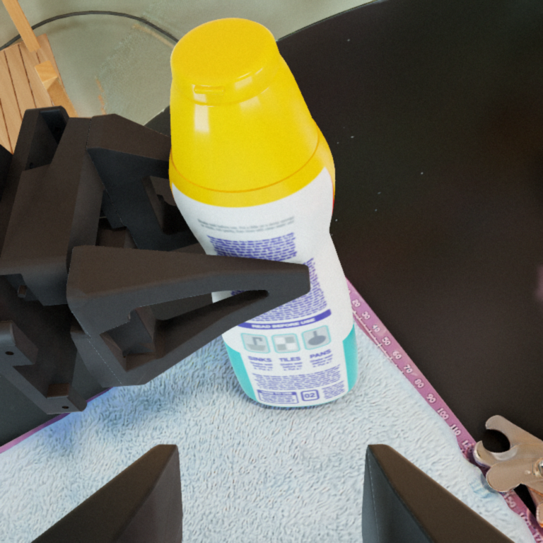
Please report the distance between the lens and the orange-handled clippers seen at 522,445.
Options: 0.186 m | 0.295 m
0.295 m
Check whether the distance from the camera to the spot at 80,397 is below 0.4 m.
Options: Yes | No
Yes
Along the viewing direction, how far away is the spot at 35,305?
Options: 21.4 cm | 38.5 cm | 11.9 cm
21.4 cm
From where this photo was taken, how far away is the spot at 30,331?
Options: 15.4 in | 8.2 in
8.2 in
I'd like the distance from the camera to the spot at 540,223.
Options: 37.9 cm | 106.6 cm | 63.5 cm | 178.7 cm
37.9 cm
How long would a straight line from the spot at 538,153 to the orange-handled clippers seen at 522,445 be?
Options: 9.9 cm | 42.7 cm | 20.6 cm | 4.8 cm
20.6 cm
